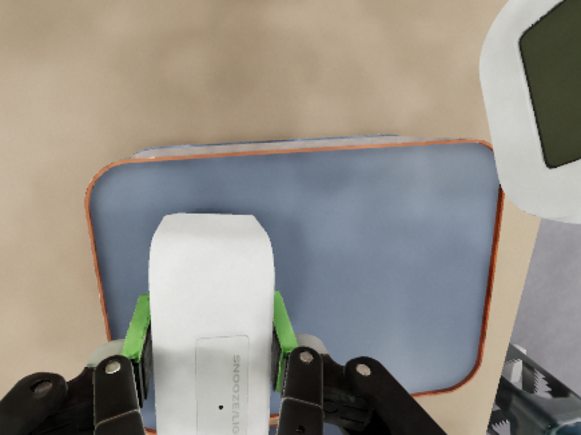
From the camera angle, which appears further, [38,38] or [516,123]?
[38,38]

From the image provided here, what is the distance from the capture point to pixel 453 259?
0.767 feet

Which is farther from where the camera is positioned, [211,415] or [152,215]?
[152,215]

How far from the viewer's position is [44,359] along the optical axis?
0.261 metres

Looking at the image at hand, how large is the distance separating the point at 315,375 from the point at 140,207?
0.424 ft

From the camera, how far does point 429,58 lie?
295mm

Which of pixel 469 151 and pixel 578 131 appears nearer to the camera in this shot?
pixel 578 131

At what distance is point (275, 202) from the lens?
7.56 inches

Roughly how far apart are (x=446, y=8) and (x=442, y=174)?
16.9cm

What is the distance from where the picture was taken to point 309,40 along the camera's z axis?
265mm

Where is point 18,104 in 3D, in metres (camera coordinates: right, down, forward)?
(-0.211, -0.088, 0.216)

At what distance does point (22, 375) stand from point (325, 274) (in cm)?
29.6

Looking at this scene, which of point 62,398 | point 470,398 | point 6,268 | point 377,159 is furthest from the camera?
point 470,398

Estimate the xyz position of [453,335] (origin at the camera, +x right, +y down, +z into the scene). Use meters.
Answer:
(0.115, 0.086, 0.249)

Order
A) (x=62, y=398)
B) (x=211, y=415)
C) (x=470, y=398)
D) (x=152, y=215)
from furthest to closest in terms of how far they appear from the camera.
(x=470, y=398)
(x=152, y=215)
(x=211, y=415)
(x=62, y=398)

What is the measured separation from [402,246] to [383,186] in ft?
0.143

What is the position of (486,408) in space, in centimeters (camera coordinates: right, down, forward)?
(22.6, 22.7, 40.9)

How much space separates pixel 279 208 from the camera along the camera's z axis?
0.635 ft

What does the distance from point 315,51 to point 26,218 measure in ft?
0.914

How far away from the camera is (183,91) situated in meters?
0.246

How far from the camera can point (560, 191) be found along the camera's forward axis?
8.9cm

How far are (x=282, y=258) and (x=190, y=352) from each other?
95 mm

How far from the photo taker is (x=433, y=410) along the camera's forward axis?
38.9 cm
